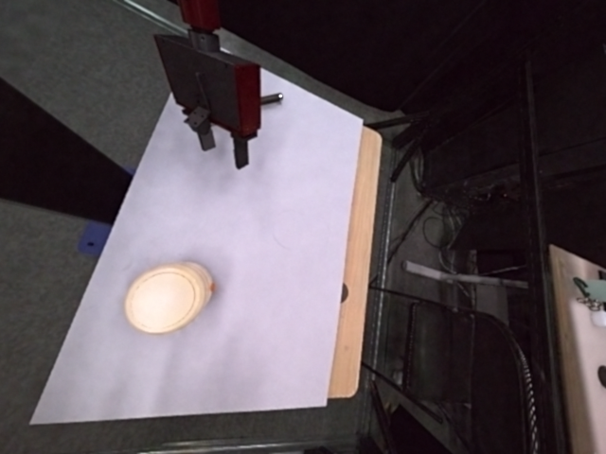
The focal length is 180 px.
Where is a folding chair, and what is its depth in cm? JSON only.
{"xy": [477, 377], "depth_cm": 57.4}
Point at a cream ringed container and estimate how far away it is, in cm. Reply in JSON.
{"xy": [169, 288], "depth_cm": 26.1}
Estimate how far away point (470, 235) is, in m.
1.457
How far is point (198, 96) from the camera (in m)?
0.265
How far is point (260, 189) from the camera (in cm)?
43.0
